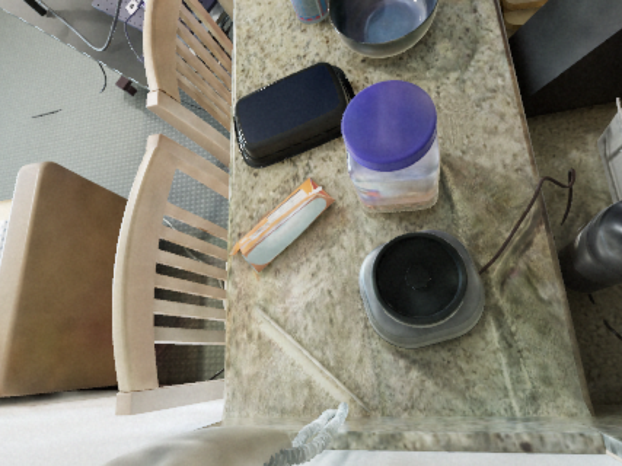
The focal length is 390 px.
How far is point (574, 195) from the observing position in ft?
2.150

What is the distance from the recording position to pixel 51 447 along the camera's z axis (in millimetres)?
534

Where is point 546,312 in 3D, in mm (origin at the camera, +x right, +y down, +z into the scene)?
(314, 106, 521)

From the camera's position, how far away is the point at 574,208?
2.132 ft

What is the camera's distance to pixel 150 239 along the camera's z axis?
2.271 feet

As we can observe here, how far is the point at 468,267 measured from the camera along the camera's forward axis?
48.8cm

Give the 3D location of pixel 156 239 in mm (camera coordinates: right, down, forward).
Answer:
(-278, 12, 705)

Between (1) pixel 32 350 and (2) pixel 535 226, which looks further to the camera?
(1) pixel 32 350

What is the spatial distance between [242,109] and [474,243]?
0.450 metres

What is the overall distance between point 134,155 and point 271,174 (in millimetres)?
1673

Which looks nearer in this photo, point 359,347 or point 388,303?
point 388,303

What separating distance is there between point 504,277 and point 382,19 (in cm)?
49.6

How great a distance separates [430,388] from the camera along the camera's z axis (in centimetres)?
53.5

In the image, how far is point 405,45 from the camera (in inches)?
25.37

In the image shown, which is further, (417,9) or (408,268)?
(417,9)

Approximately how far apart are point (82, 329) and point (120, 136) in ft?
4.003

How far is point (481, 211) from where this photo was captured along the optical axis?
580mm
